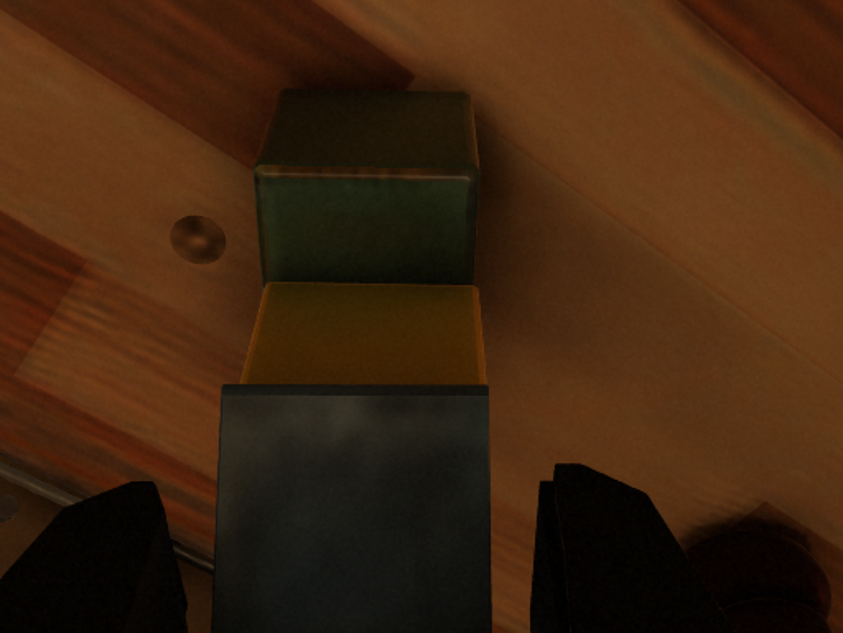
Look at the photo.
1. Compared with the jaws, is the spot at 65,358 on the left or the right?
Compared with the jaws, the spot at 65,358 is off to the left.
2. How far is the spot at 526,231 in front of your fingers, counting only the direction they point?
Along the tool axis, the spot at 526,231 sits beyond the tool tip by 62mm.
3. Which direction and how far sideways to align the fingertips with the spot at 486,188?
To line the gripper up with the spot at 486,188, it needs to move 18mm to the right.
4. I need to line up with the spot at 526,231. How far sideways?
The side-to-side move that centers the gripper on the spot at 526,231 is 25mm to the right.
5. What forward advance puts the fingertips level with the spot at 65,358?
The along-axis distance from the fingertips to the spot at 65,358 works out to 63mm.
6. Tell me the along-axis distance from the gripper's tips to the spot at 486,188.
The gripper's remaining advance to be level with the spot at 486,188 is 62mm.
